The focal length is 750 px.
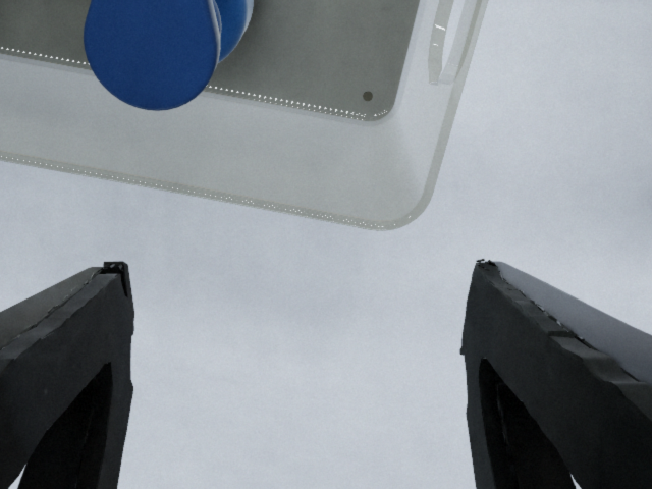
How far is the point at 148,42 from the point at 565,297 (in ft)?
0.407

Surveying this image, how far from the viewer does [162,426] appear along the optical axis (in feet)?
1.028

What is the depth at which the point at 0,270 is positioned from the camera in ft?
0.908

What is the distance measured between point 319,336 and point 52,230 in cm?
10.7

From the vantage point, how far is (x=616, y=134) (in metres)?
0.247

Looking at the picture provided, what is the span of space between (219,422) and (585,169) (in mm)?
175

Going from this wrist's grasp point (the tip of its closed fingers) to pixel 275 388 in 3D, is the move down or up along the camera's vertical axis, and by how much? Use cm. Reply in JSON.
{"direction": "down", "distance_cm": 5.1}

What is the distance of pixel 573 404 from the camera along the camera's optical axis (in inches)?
2.43

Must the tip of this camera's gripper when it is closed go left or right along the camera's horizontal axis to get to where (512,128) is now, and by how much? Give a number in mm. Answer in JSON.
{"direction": "right", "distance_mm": 65}

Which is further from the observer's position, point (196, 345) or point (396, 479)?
point (396, 479)

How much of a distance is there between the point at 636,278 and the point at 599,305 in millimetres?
16

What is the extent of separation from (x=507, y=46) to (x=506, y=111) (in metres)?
0.021

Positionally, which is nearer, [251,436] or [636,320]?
[636,320]

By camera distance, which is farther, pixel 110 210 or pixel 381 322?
pixel 381 322

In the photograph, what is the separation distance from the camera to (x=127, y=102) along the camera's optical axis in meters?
0.179

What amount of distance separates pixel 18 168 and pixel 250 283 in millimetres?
91

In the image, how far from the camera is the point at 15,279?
0.279m

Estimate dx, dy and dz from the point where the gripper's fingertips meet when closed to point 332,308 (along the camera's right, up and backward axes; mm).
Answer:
(6, -16, -181)

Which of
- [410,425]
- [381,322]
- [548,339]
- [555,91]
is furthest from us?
[410,425]

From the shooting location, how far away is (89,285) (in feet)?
0.288

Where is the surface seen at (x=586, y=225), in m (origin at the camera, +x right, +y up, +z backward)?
(0.091, 0.007, -0.264)

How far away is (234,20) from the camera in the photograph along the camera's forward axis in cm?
20.7

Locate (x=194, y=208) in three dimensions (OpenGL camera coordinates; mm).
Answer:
(-47, 13, -263)

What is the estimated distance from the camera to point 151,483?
330 mm

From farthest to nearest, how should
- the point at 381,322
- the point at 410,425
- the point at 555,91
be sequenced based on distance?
the point at 410,425 > the point at 381,322 > the point at 555,91

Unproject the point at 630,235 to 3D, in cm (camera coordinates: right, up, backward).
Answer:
(10.7, 0.3, -26.6)

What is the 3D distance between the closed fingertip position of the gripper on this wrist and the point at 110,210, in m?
0.179
